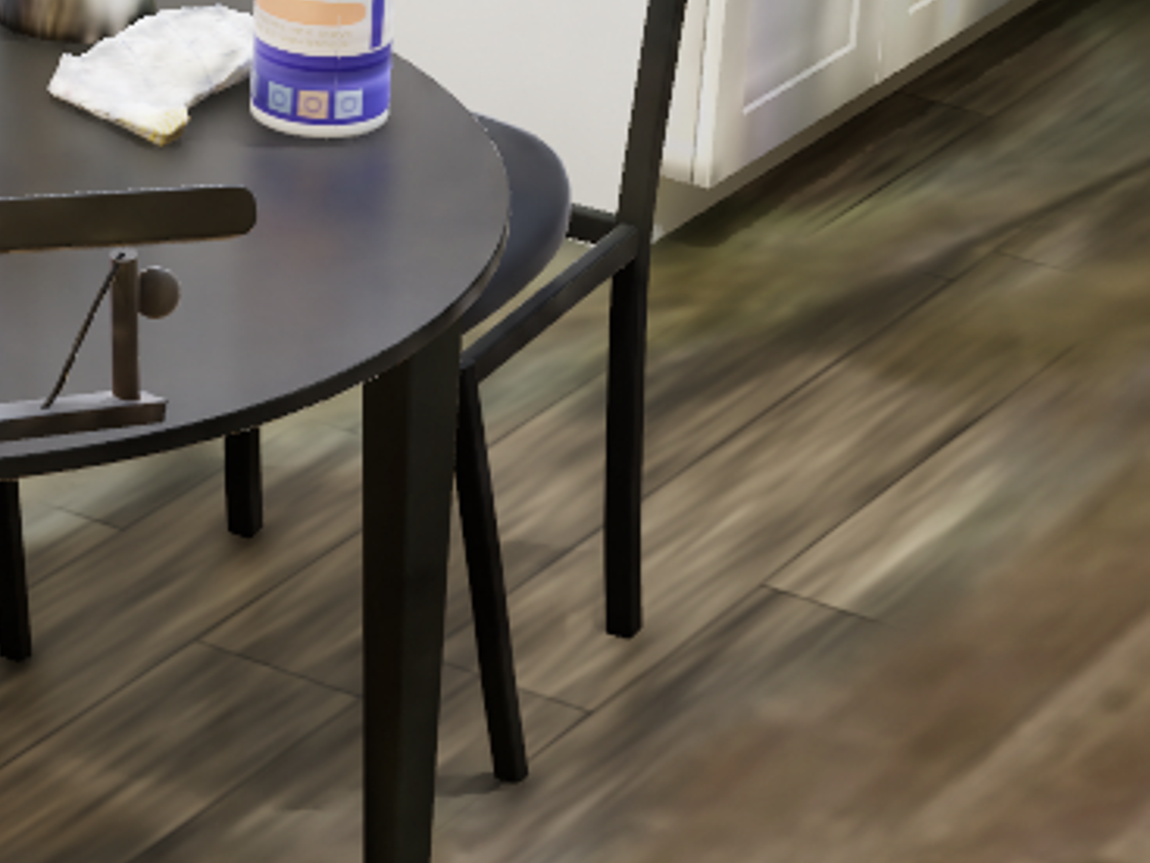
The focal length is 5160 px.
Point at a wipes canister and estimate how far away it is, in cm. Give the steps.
Position in the image: (314, 1)
Edge pixels: (253, 14), (393, 20)
Size in pixels = sqrt((393 - 253)**2 + (20 - 14)**2) = 140 px
Physical size ~ 10.5 cm
Depth = focal length * physical size / size in pixels = 5160 * 10.5 / 140 = 387.0 cm
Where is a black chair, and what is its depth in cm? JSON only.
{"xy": [529, 192], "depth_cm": 450.6}
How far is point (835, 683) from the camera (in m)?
4.774
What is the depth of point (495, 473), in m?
5.143
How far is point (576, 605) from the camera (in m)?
4.890
